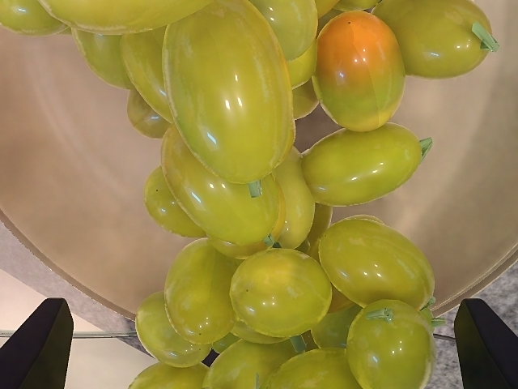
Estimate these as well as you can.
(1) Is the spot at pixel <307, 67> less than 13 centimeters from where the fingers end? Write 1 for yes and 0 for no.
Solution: 1
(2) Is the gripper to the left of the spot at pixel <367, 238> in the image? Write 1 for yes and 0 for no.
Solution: 1
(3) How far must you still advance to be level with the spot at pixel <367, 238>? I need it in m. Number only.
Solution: 0.015
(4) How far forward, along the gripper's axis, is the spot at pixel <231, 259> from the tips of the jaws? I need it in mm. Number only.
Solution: 24
